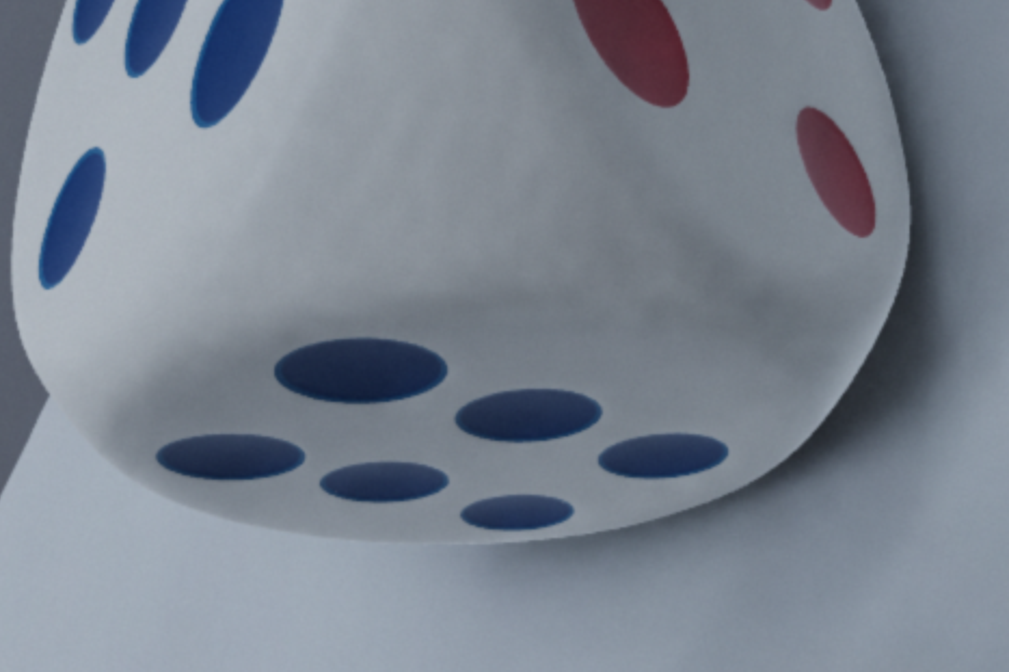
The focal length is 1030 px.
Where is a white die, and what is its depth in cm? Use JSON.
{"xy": [610, 96], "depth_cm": 8.0}
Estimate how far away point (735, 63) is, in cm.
10.0
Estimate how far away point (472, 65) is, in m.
0.07
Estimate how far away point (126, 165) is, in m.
0.10
